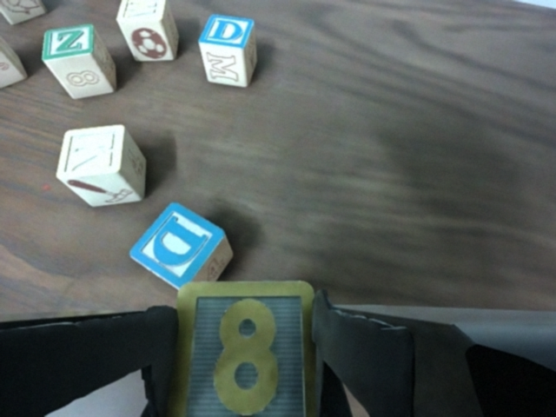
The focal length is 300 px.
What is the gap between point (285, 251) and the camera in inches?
6.28

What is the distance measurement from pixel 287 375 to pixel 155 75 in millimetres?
225

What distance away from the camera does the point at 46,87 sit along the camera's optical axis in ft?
0.697

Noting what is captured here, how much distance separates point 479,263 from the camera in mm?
157

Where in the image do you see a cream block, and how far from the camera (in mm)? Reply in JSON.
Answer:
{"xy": [108, 161], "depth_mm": 148}

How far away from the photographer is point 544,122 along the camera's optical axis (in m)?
0.201

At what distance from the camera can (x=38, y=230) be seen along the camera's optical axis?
16.4 centimetres

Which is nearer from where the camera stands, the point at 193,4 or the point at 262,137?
the point at 262,137

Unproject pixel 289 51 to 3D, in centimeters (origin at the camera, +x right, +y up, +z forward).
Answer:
(0.9, 12.1, 23.1)

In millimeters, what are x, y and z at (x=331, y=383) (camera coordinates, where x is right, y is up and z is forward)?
(12, -40, 69)

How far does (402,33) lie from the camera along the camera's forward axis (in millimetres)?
242

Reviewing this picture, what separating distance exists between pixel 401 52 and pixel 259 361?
0.816 feet

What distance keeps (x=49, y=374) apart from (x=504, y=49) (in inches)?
12.47

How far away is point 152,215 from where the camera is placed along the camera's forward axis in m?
0.168

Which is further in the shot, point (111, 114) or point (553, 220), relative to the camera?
point (111, 114)

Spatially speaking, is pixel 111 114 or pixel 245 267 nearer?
pixel 245 267

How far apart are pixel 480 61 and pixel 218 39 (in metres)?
0.195

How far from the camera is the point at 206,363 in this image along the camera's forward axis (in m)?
0.061
